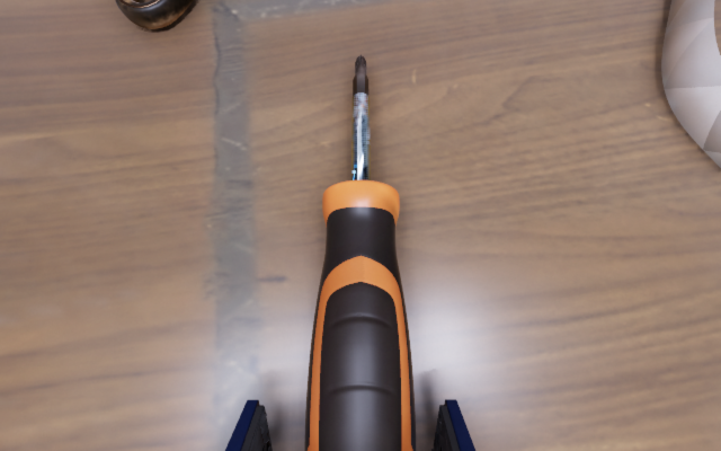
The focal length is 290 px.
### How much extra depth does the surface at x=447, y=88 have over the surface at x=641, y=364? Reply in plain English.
The additional distance from the camera to the surface at x=447, y=88, beyond the surface at x=641, y=364, is 1.4 inches.

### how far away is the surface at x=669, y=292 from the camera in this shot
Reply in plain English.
The depth of the surface at x=669, y=292 is 5.0 inches.

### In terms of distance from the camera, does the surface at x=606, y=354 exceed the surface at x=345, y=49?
No

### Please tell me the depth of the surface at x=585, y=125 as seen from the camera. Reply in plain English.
Relative to the camera, the surface at x=585, y=125 sits at a depth of 5.8 inches.

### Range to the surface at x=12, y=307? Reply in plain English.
By my estimate, the surface at x=12, y=307 is 4.9 inches from the camera.

